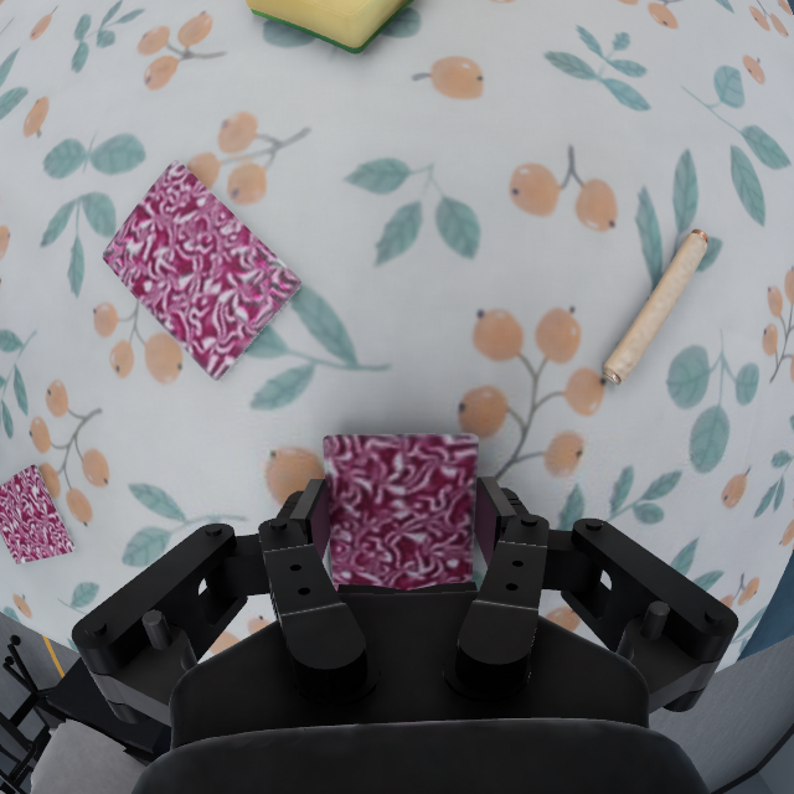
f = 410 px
From the hand camera's perspective, the card @ (181, 266) is offset from the gripper centerline by 10 cm up.
From the hand camera's perspective, the pink patterned playing card @ (24, 535) is offset from the gripper centerline by 5 cm down.
From the hand camera's perspective, the light brown wooden stick @ (675, 281) is offset from the gripper centerline by 9 cm up.
Seen from the wrist camera, the card @ (181, 266) is offset from the fingertips by 9 cm to the left.
Measured against the claw, the light brown wooden stick @ (675, 281) lies right.
Relative to my fingers, the pink patterned playing card @ (24, 535) is on my left.
Projected onto the approach axis, the distance from the fingertips to the pink patterned playing card @ (24, 535) comes to 2 cm.
